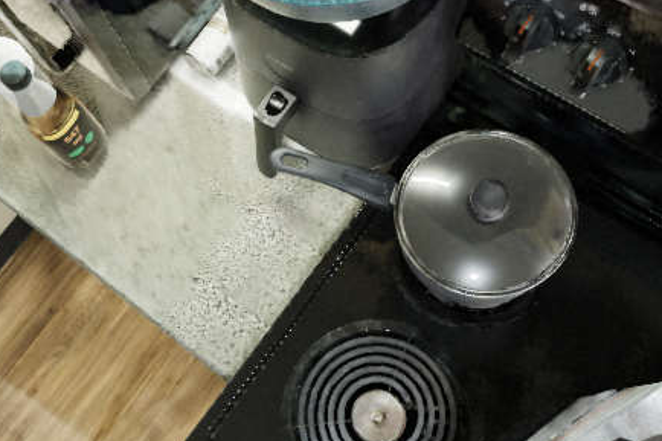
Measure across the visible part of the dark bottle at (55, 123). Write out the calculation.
Real size ≈ 7.7 cm
Opposite edges: (38, 141), (79, 100)
Size in pixels = √((79 - 38)² + (141 - 100)²) = 58 px
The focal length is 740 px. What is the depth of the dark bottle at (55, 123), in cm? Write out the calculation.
Depth = focal length × real size / size in pixels = 740 × 7.7 / 58 = 98.2 cm
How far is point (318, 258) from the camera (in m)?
0.989
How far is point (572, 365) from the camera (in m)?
0.858
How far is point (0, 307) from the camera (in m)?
1.968
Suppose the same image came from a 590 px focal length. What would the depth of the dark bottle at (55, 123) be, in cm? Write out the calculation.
Depth = focal length × real size / size in pixels = 590 × 7.7 / 58 = 78.3 cm
